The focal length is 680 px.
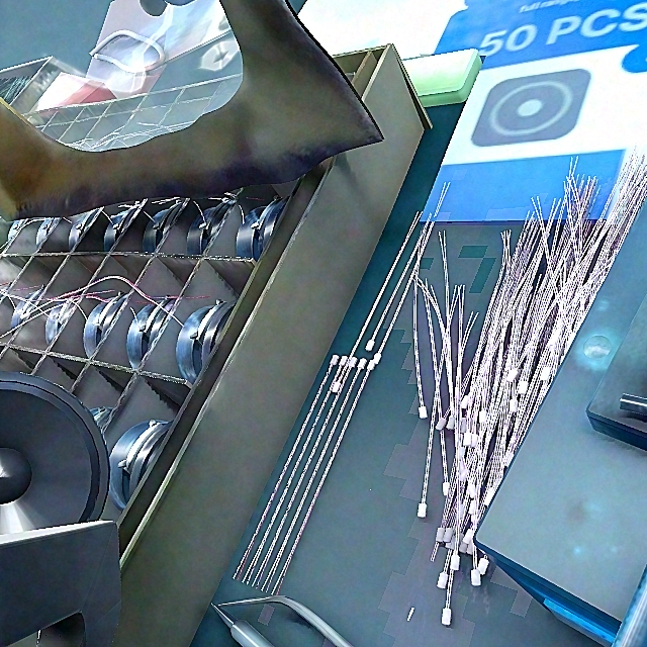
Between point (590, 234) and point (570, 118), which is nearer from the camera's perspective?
point (590, 234)

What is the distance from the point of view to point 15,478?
0.628ft

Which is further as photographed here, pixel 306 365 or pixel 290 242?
pixel 306 365

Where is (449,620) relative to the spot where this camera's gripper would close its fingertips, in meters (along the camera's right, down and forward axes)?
(0.040, 0.079, 0.163)

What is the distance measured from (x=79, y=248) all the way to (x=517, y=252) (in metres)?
0.279

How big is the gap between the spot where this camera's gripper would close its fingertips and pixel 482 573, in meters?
0.184

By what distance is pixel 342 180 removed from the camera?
363mm

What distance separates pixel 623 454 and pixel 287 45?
218 mm

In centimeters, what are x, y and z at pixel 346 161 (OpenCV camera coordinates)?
(1.2, -8.8, 36.5)

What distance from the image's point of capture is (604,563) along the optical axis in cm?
17.8

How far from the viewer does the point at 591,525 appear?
0.185 m

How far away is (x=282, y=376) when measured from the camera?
0.342m

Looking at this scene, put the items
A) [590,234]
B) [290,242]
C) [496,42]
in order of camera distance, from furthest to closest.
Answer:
[496,42], [290,242], [590,234]

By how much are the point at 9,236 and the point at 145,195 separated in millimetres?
212

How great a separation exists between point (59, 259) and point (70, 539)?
41.0cm

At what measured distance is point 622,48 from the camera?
391mm

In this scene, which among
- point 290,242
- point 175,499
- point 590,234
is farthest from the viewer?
point 290,242

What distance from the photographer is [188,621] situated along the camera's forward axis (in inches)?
12.16

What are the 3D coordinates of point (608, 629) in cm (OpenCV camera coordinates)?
(7.7, 8.2, 18.2)

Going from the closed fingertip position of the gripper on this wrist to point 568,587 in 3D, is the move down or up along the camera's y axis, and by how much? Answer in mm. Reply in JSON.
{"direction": "down", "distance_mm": 35}

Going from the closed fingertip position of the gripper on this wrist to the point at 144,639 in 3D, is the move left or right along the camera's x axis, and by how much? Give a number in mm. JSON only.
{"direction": "left", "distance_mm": 85}

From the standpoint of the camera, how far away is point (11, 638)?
6.6cm

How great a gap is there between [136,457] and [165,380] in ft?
0.125

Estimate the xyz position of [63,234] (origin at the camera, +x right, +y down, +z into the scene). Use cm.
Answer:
(-18.6, -6.4, 48.2)

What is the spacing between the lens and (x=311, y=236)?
34.6 centimetres

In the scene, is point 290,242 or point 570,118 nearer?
point 290,242
